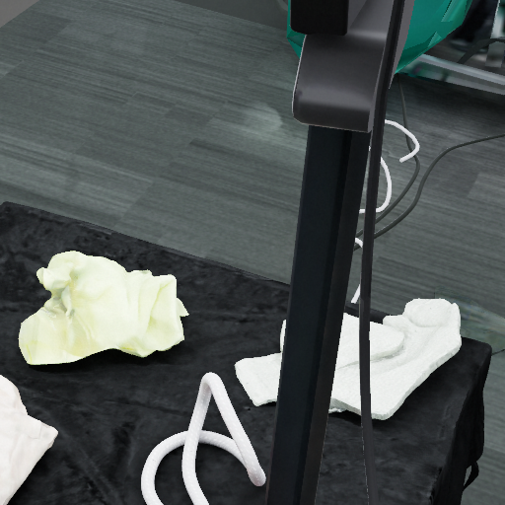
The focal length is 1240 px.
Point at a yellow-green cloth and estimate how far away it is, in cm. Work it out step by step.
Pixel: (131, 308)
Edge pixels: (39, 309), (177, 298)
Apparent span = √((177 − 39)² + (309 − 298)²) = 138 px
Physical span ≈ 14.6 cm
Depth = focal length × physical span ÷ apparent span = 1240 × 14.6 ÷ 138 = 131.2 cm
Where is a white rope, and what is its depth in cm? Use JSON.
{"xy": [205, 391], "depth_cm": 117.3}
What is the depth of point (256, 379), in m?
1.29
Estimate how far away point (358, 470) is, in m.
1.21
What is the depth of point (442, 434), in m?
1.26
